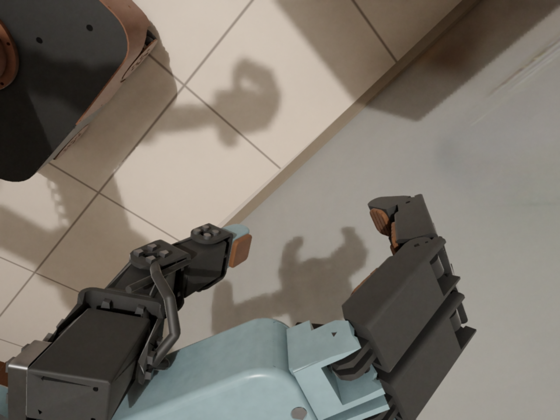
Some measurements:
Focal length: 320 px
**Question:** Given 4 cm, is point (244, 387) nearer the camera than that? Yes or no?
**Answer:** No

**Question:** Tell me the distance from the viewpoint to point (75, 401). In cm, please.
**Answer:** About 9.0 cm

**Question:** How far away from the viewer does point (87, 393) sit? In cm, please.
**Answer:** About 8.9 cm

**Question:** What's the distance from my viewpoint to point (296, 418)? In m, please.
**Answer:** About 0.101 m

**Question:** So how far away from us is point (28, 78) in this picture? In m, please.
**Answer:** About 0.691 m

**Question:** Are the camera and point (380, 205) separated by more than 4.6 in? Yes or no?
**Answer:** Yes

